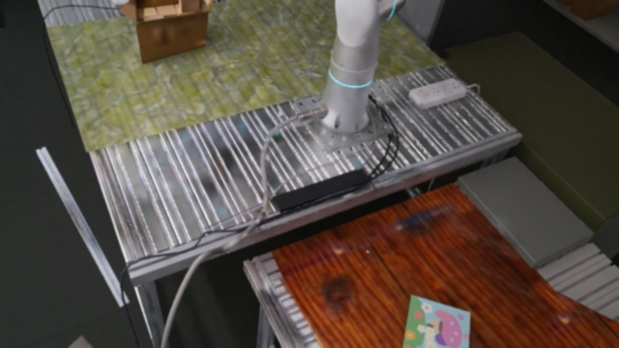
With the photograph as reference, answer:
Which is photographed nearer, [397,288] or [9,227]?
[397,288]

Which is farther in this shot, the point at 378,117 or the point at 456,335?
the point at 378,117

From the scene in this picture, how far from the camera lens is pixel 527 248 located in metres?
1.35

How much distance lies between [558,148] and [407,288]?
2.529 feet

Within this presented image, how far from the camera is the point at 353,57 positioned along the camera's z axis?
1.27m

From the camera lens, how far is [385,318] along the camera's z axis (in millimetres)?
1194

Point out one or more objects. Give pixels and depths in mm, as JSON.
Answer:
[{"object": "white power strip", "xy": [456, 89], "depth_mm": 1618}, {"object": "brown cardboard box", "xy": [156, 38], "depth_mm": 1531}]

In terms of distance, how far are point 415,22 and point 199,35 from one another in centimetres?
82.3

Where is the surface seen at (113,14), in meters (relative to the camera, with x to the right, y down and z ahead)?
(-0.687, -0.562, 1.742)

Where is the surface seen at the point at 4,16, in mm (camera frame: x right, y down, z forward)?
(-1788, -921, 2908)

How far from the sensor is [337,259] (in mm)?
1289

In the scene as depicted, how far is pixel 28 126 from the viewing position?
2.36 metres

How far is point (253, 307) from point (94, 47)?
42.05 inches

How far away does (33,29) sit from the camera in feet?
9.38

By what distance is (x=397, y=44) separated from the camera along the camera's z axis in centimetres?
181.4

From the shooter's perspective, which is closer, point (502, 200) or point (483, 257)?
point (483, 257)

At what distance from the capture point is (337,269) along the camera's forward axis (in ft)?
4.17

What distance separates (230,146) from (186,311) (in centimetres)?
77.7
